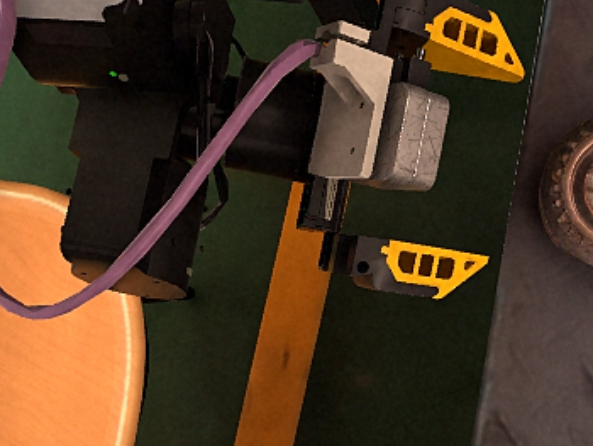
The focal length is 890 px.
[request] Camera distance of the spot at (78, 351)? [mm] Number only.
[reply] 848
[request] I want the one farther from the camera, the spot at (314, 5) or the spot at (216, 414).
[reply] spot at (216, 414)
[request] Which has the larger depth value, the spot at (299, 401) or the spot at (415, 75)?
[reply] spot at (299, 401)
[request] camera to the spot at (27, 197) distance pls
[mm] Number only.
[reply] 881
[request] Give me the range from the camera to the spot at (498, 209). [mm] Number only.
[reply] 1192
